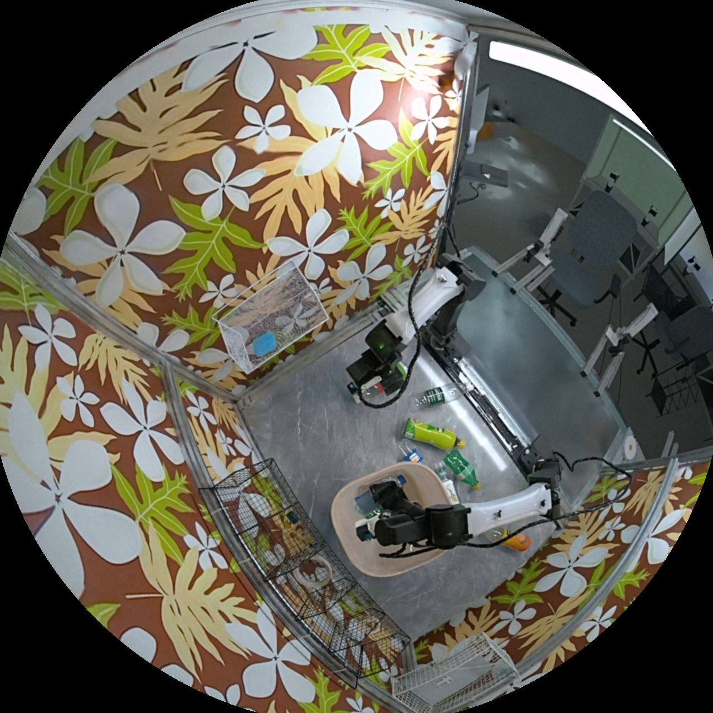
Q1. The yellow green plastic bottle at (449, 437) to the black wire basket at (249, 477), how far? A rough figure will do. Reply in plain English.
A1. The real-world distance between the yellow green plastic bottle at (449, 437) and the black wire basket at (249, 477) is approximately 58cm.

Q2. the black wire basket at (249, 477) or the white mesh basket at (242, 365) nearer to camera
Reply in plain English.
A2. Of the black wire basket at (249, 477) and the white mesh basket at (242, 365), the one in front from the camera's view is the black wire basket.

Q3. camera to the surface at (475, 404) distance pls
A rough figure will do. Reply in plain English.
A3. The camera sees the surface at (475, 404) at a depth of 82cm.

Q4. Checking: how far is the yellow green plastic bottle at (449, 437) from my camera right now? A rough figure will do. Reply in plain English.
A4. Measured from the camera, the yellow green plastic bottle at (449, 437) is 72cm away.

